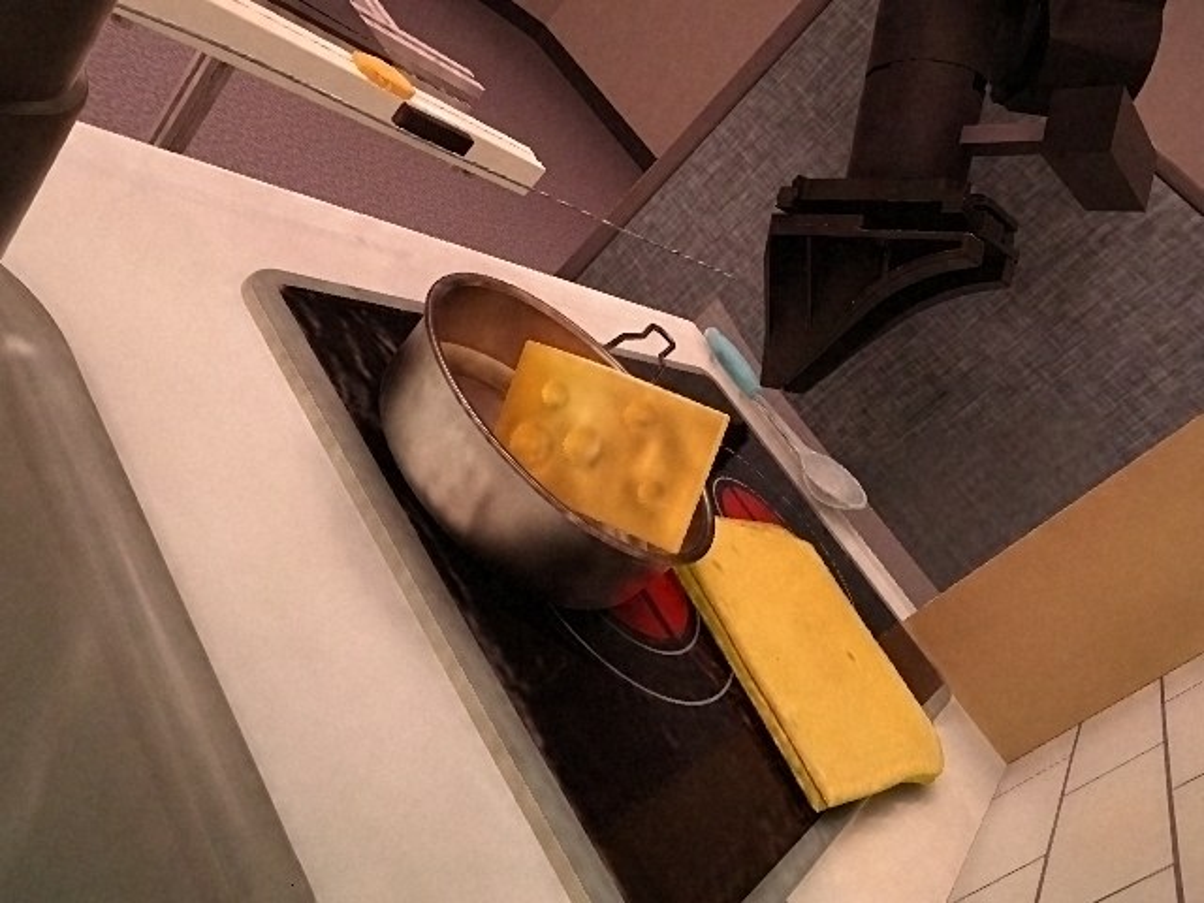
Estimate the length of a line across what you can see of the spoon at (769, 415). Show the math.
True span: about 12.1 cm
Opposite edges: (709, 349), (855, 509)
Span in the image = sqrt((855 - 709)^2 + (509 - 349)^2) = 217 px
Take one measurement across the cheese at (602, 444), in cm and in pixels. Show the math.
True span: about 5.5 cm
Opposite edges: (504, 405), (704, 485)
Span in the image = sqrt((704 - 504)^2 + (485 - 405)^2) = 215 px
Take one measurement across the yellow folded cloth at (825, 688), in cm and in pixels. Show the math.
True span: about 10.1 cm
Opposite edges: (726, 517), (885, 790)
Span in the image = sqrt((885 - 726)^2 + (790 - 517)^2) = 316 px
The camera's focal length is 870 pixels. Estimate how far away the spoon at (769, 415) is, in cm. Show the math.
Depth = focal length * true span / span in the image = 870 * 12.1 / 217 = 48.5 cm
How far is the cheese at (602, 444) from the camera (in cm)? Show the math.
Depth = focal length * true span / span in the image = 870 * 5.5 / 215 = 22.3 cm
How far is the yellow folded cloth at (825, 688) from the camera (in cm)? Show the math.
Depth = focal length * true span / span in the image = 870 * 10.1 / 316 = 27.8 cm
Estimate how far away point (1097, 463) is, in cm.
47.3
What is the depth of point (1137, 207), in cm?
39.6
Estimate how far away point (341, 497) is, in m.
0.19
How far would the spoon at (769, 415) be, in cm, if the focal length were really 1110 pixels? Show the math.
Depth = focal length * true span / span in the image = 1110 * 12.1 / 217 = 61.9 cm
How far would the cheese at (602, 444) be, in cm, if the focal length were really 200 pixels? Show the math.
Depth = focal length * true span / span in the image = 200 * 5.5 / 215 = 5.1 cm
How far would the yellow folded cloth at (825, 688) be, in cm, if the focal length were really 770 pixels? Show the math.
Depth = focal length * true span / span in the image = 770 * 10.1 / 316 = 24.6 cm
